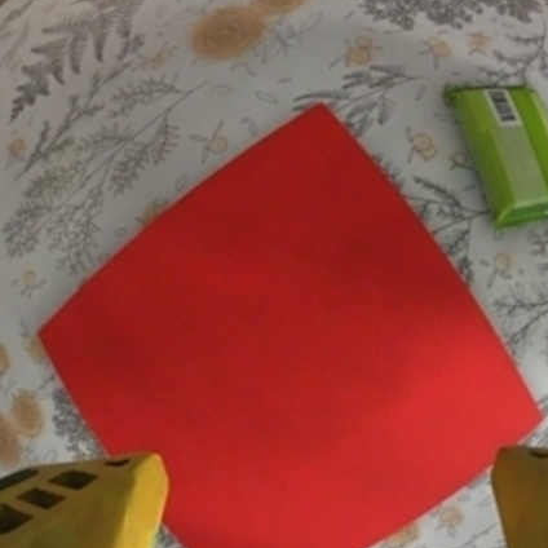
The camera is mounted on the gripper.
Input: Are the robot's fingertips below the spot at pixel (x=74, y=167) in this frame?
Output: Yes.
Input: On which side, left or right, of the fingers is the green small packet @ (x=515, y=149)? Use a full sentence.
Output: The side of the gripper that the green small packet @ (x=515, y=149) is on is the right.
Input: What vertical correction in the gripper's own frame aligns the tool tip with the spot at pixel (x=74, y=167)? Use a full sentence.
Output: For the arm to point straight at the spot at pixel (x=74, y=167), its up/down shift in the end effector's frame is 3.7 inches up.
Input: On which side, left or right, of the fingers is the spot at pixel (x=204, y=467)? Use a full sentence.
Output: The side of the gripper that the spot at pixel (x=204, y=467) is on is the left.
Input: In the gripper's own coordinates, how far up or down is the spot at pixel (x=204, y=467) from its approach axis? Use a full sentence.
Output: For the arm to point straight at the spot at pixel (x=204, y=467), its up/down shift in the gripper frame is 2.0 inches down.
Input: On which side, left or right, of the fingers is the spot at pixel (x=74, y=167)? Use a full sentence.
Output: The side of the gripper that the spot at pixel (x=74, y=167) is on is the left.
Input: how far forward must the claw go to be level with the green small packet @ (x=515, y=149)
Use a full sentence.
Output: The gripper's remaining advance to be level with the green small packet @ (x=515, y=149) is 3.3 inches.
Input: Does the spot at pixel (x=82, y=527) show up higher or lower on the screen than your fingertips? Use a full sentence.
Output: In the image, the spot at pixel (x=82, y=527) appears lower than the fingertips.
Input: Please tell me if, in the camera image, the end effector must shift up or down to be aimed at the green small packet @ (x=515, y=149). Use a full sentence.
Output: From the wrist cam's viewpoint, getting the tool on the green small packet @ (x=515, y=149) means going up.
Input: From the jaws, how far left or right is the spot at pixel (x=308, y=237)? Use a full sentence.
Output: Laterally, the spot at pixel (x=308, y=237) lies away from the gripper tips by 0.4 inches to the left.
